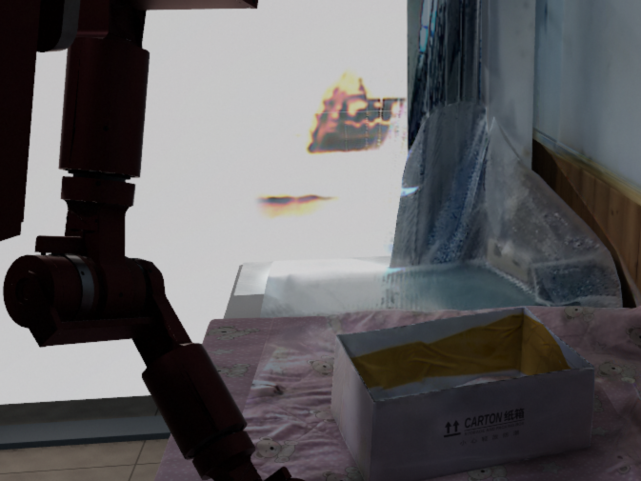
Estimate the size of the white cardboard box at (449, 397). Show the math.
Real size ≈ 37.7 cm
Endpoints: (332, 415), (594, 375)
Size in the image = sqrt((594 - 332)^2 + (415 - 375)^2) = 265 px
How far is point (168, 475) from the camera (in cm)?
109.2
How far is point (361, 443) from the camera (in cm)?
108.4
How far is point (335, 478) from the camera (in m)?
1.080
